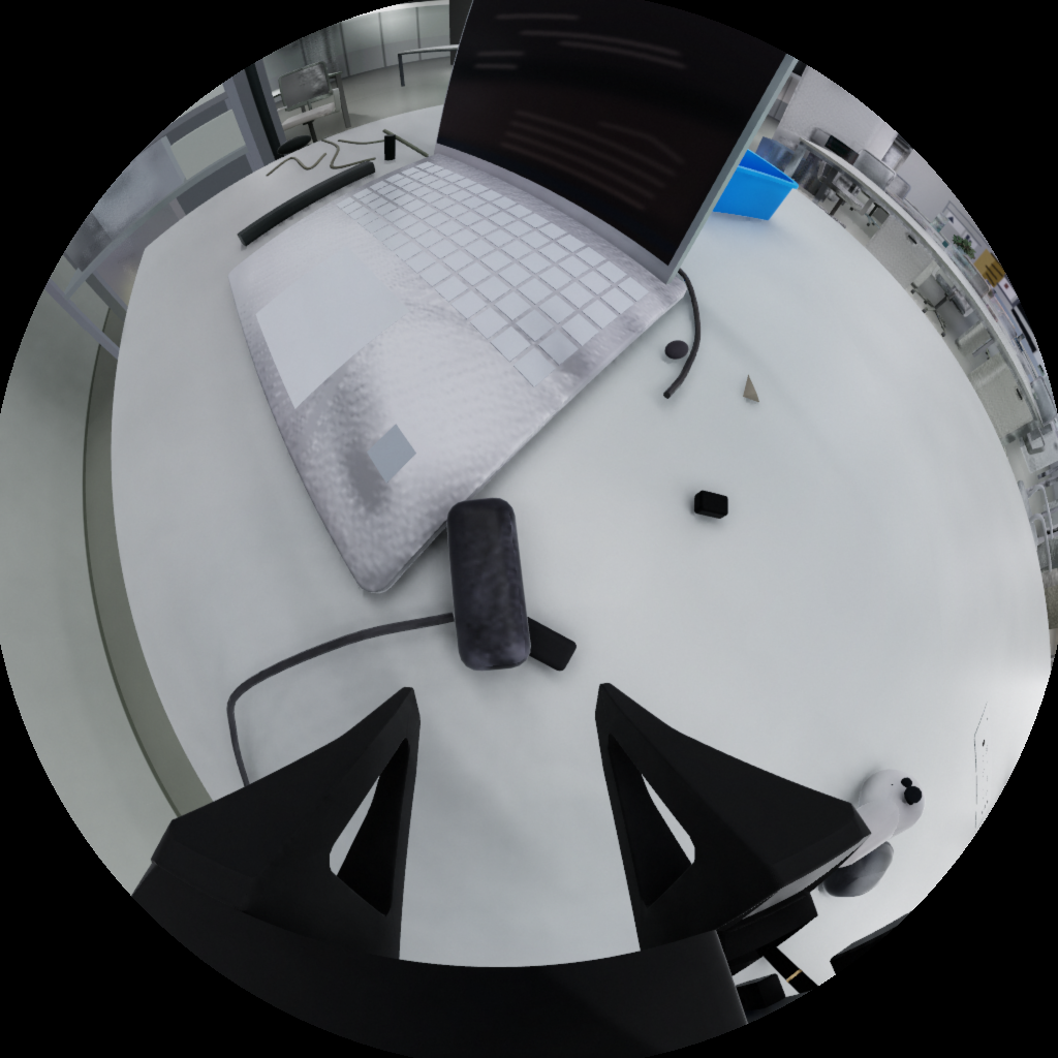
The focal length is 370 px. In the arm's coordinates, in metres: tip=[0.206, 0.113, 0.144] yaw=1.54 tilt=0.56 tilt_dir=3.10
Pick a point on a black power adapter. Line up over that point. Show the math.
Black power adapter: pixel (490, 627)
Spot straight below the gripper: (506, 670)
Offset right in the image: about -0.006 m
Offset up in the image: about 0.022 m
Image right, in the arm's axes = (cos(yaw), sin(yaw)) = (cos(1.54), sin(1.54)) = (0.031, 1.000)
Image up, in the arm's axes = (-sin(yaw), cos(yaw)) = (-1.000, 0.031)
Move = offset right * image right + offset up * image up = -0.006 * (0.031, 1.000) + 0.022 * (-1.000, 0.031) = (-0.022, -0.005) m
New position = tip + move = (0.206, 0.113) + (-0.022, -0.005) = (0.184, 0.108) m
Distance to move = sqrt((-0.022)^2 + (-0.005)^2) = 0.023 m
Lined up before moving (within 0.02 m)? 0.023 >= 0.02, so no
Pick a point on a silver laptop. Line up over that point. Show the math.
Silver laptop: pixel (503, 218)
Spot straight below the gripper: (506, 670)
Offset right in the image: about -0.001 m
Offset up in the image: about 0.340 m
Image right, in the arm's axes = (cos(yaw), sin(yaw)) = (cos(1.54), sin(1.54)) = (0.031, 1.000)
Image up, in the arm's axes = (-sin(yaw), cos(yaw)) = (-1.000, 0.031)
Move = offset right * image right + offset up * image up = -0.001 * (0.031, 1.000) + 0.340 * (-1.000, 0.031) = (-0.340, 0.010) m
New position = tip + move = (0.206, 0.113) + (-0.340, 0.010) = (-0.134, 0.123) m
Distance to move = sqrt((-0.340)^2 + 0.010^2) = 0.340 m
Lined up before moving (within 0.02 m)? 0.340 >= 0.02, so no
